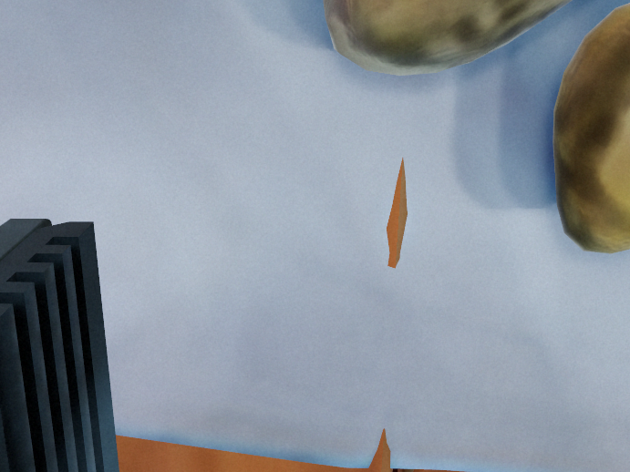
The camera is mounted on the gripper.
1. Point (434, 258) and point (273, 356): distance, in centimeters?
Around 4.0 cm
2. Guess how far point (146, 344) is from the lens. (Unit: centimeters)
Around 21.0 cm
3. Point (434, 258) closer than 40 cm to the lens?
Yes
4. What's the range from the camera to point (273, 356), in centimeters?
Around 20.8 cm
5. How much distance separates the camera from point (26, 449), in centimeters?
Around 6.8 cm
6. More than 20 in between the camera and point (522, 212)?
No
